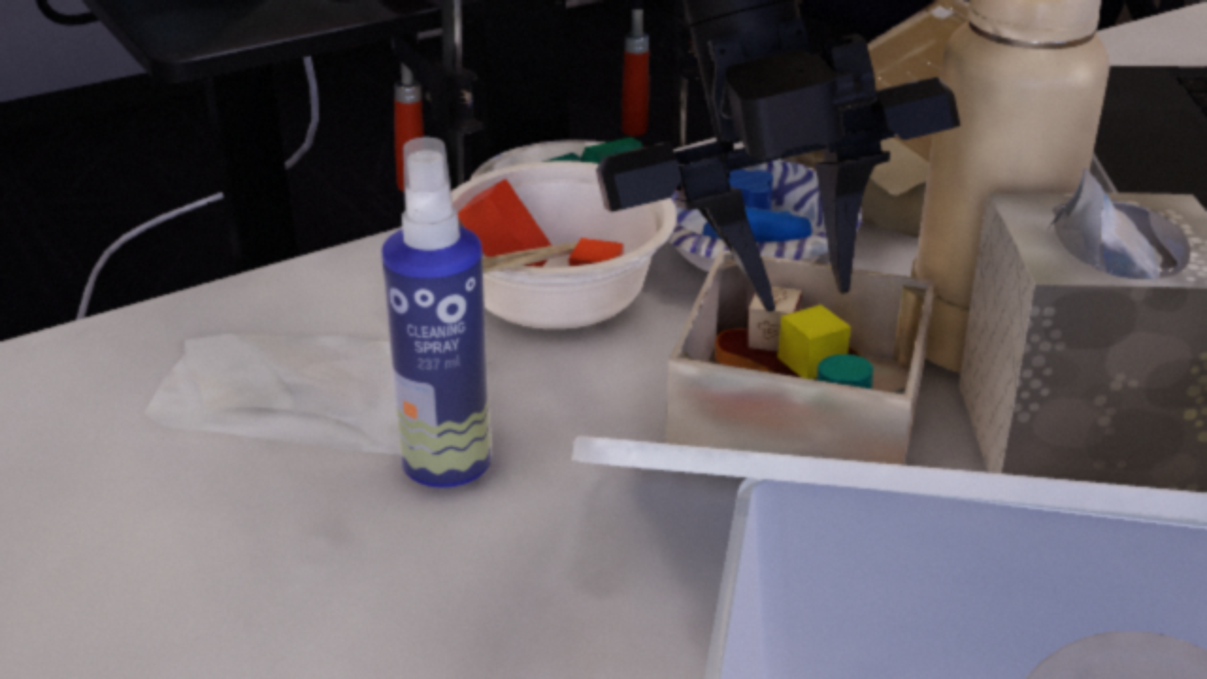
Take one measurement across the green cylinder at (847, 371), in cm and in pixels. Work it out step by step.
True size ~ 3.0 cm
Edge pixels: (817, 371), (873, 371)
Apparent size = 873 - 817 = 56 px
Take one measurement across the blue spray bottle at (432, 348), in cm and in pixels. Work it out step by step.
True size ~ 4.9 cm
Edge pixels: (390, 351), (486, 346)
Apparent size = sqrt((486 - 390)**2 + (351 - 346)**2) = 96 px
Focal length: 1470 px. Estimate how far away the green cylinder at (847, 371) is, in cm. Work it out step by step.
Distance from the camera = focal length * true size / apparent size = 1470 * 3.0 / 56 = 78.8 cm
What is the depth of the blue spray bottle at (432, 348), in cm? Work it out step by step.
Distance from the camera = focal length * true size / apparent size = 1470 * 4.9 / 96 = 75.0 cm
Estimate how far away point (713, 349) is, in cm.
90.6
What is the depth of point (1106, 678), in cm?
60.6
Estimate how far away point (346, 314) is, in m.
0.950
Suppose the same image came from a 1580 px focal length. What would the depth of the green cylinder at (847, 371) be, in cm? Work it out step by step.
Distance from the camera = focal length * true size / apparent size = 1580 * 3.0 / 56 = 84.6 cm
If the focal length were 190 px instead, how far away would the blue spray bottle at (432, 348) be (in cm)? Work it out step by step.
Distance from the camera = focal length * true size / apparent size = 190 * 4.9 / 96 = 9.7 cm
